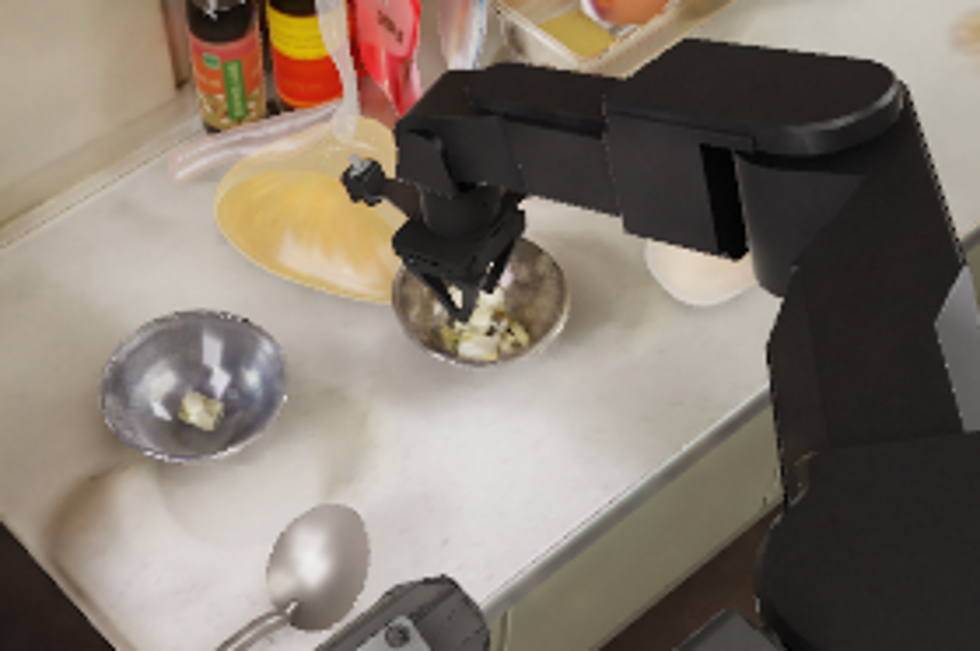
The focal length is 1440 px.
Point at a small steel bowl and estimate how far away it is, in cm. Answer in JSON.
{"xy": [215, 341], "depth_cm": 118.8}
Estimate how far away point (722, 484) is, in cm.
170.8
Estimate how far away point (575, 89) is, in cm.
91.8
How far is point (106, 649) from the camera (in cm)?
107.4
